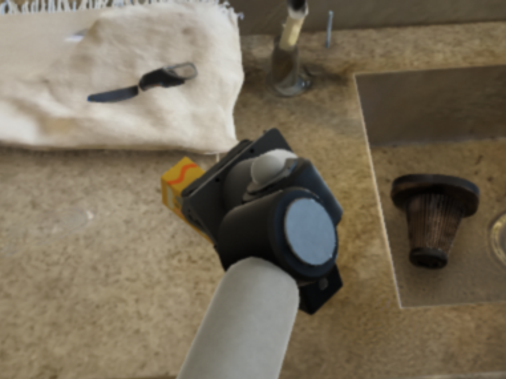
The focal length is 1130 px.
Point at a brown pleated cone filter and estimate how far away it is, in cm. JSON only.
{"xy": [432, 230], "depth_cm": 131.9}
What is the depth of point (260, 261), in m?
0.722
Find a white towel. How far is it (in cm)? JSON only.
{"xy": [71, 48], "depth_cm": 115.5}
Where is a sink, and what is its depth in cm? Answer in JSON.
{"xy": [470, 91], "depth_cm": 137.4}
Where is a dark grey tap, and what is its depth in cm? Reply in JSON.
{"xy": [286, 48], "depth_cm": 126.5}
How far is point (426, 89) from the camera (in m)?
1.367
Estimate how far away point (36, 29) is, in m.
1.169
